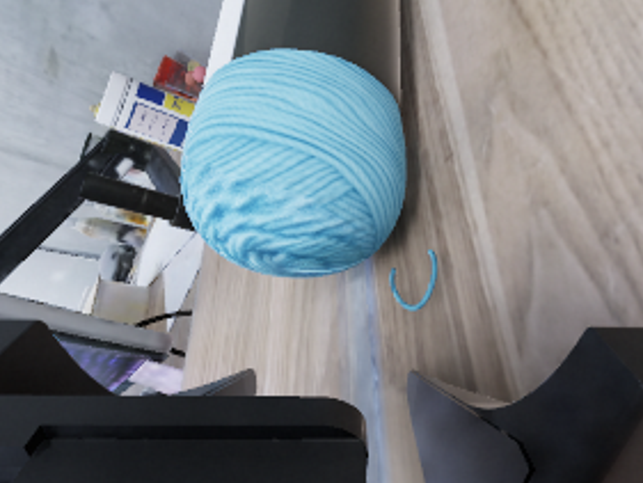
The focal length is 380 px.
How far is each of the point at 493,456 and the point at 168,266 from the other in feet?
2.770

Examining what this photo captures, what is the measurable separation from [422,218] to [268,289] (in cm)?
14.9

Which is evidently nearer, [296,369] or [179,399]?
[179,399]

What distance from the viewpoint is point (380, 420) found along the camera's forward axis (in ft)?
0.559

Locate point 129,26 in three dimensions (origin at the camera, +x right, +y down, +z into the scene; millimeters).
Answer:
(-413, -479, 854)

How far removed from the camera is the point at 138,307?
34.95 inches

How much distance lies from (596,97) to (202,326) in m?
0.360

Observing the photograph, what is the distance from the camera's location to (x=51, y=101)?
107.7 centimetres

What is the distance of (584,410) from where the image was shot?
1.90 inches

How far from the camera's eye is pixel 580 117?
125 millimetres

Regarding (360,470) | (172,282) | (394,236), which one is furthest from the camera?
(172,282)

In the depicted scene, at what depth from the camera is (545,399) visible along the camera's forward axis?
0.187ft

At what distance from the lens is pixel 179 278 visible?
29.44 inches

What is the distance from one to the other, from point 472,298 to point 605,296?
46 millimetres

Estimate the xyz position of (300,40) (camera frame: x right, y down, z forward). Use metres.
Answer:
(-0.007, -0.084, 0.153)

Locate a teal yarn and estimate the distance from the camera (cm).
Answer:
(307,168), 13.7 cm

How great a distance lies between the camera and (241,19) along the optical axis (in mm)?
169

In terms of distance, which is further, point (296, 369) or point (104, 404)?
point (296, 369)
